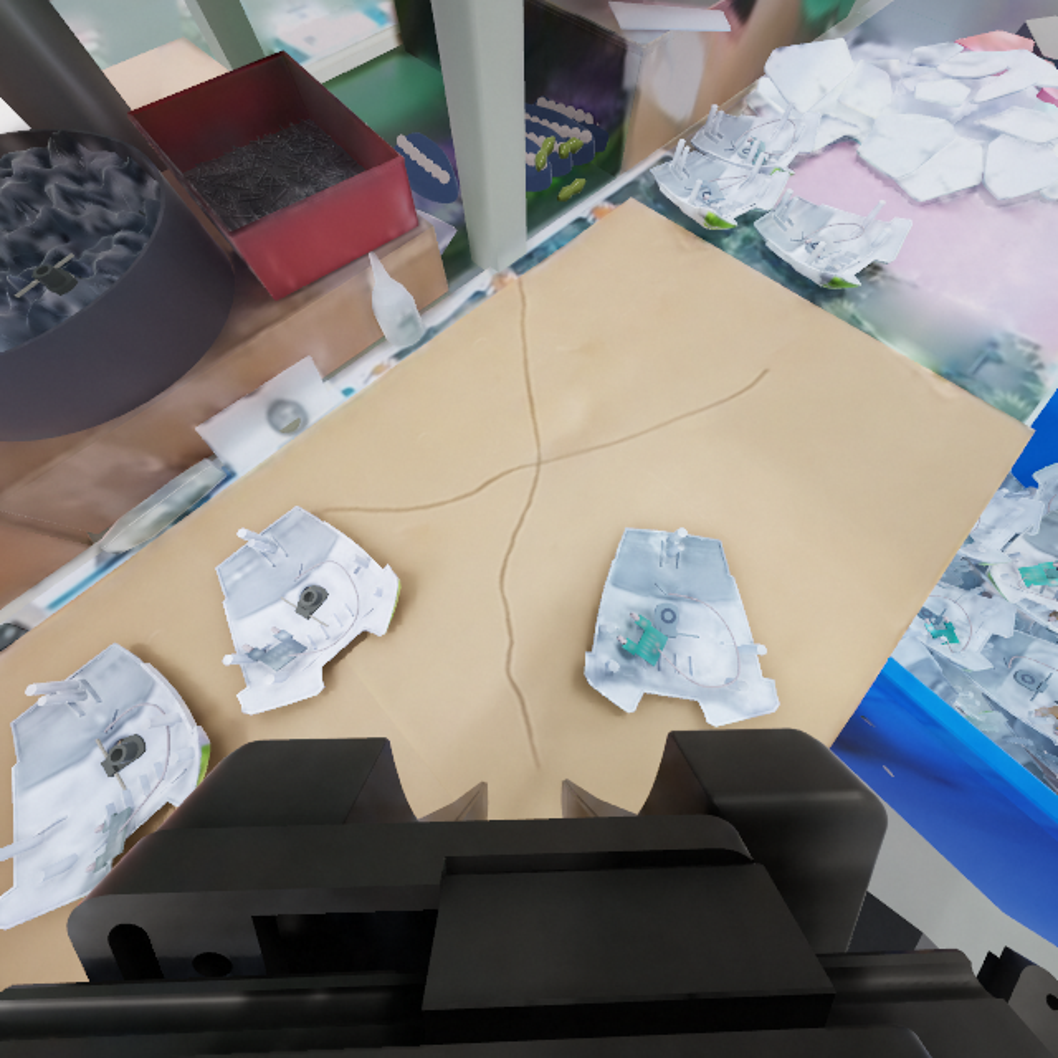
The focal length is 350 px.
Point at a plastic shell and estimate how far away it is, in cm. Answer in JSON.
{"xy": [840, 243], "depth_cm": 32.6}
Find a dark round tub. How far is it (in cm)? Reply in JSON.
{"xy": [141, 339], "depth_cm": 20.7}
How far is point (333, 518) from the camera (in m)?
0.25
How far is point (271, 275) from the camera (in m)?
0.24
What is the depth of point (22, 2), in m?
0.22
